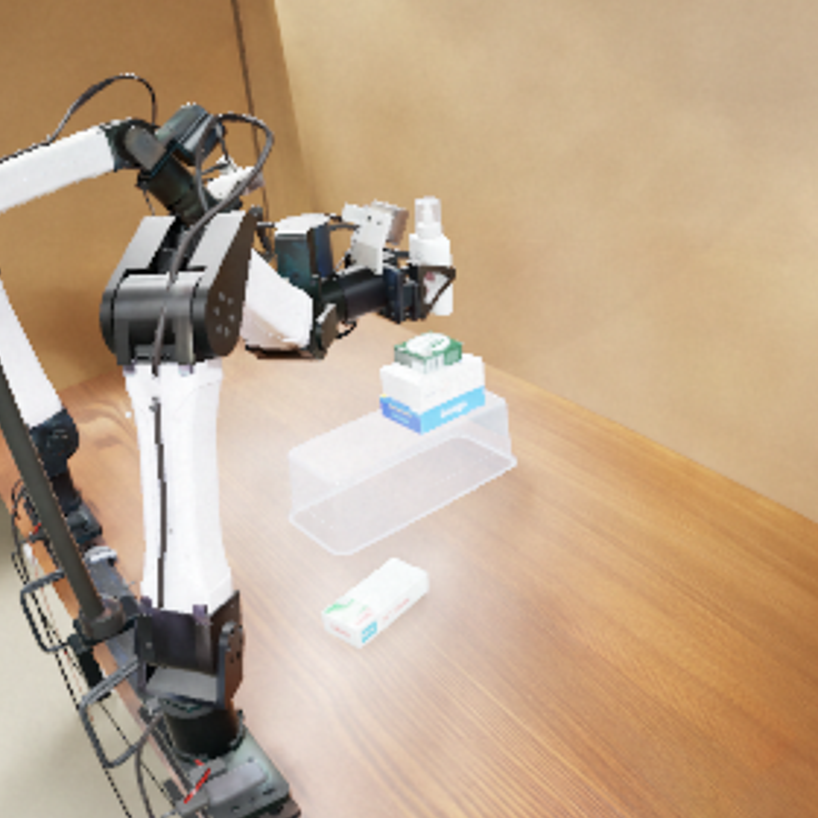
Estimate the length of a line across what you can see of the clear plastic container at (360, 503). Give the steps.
Physical size ~ 31.7 cm
Opposite edges: (289, 515), (507, 416)
Size in pixels = sqrt((507 - 289)**2 + (515 - 416)**2) = 239 px
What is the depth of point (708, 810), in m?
0.617
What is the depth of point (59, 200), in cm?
142.0
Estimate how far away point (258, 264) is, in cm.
69.2
